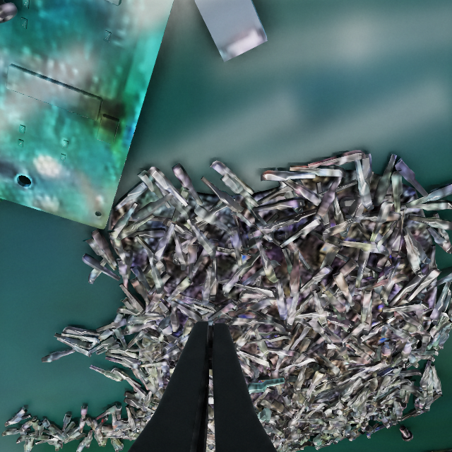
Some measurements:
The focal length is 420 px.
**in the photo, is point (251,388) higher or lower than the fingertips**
Lower.

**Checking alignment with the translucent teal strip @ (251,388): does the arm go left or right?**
Right.

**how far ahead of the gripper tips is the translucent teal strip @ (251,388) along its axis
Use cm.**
Approx. 0.8 cm.

